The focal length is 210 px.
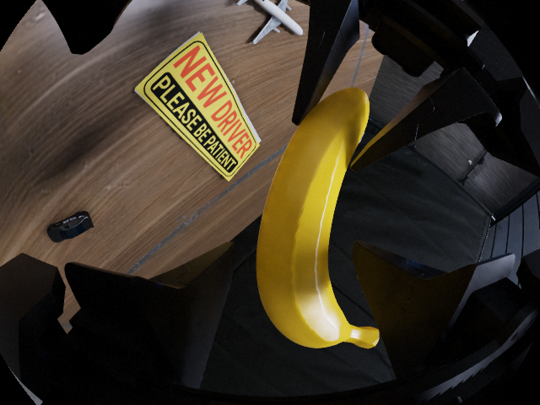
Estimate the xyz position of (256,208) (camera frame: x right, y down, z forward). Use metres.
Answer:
(-0.041, 0.020, 0.665)

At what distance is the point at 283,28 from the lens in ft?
0.84

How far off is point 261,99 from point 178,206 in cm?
24.8

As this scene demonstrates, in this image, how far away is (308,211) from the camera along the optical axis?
0.289 feet

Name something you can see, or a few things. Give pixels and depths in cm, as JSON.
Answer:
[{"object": "black toy car", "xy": [63, 231], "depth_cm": 18.2}, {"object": "yellow toy banana", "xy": [295, 219], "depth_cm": 8.7}, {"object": "white toy airplane", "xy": [272, 23], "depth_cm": 22.7}]

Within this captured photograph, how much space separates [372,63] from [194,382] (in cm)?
82.2

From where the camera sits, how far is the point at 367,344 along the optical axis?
104 mm

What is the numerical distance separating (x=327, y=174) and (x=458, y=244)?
968 mm

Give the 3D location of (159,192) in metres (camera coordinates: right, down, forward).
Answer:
(-0.180, -0.016, 0.317)

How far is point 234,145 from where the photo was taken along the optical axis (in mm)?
376

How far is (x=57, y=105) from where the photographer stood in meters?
0.12

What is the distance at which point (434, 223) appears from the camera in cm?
69.5

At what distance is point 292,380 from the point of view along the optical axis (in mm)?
482

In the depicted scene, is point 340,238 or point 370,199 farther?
point 370,199

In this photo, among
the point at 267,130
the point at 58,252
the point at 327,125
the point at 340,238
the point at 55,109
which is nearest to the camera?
the point at 327,125

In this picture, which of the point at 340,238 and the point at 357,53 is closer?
the point at 357,53

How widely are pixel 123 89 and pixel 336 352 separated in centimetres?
76.5

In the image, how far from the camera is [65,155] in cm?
15.5
